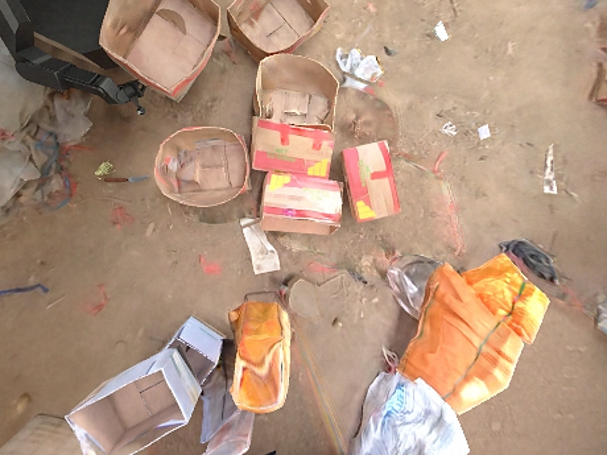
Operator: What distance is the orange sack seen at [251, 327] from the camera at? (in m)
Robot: About 1.60 m
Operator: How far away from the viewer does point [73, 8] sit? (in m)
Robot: About 1.50 m
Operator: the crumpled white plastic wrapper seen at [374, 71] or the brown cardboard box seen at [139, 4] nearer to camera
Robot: The brown cardboard box
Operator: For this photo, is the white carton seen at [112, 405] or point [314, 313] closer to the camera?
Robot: The white carton seen at [112, 405]
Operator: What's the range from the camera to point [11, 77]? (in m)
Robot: About 1.52 m
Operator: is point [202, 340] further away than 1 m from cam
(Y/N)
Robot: Y
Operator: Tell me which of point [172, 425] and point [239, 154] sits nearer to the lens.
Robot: Point [172, 425]
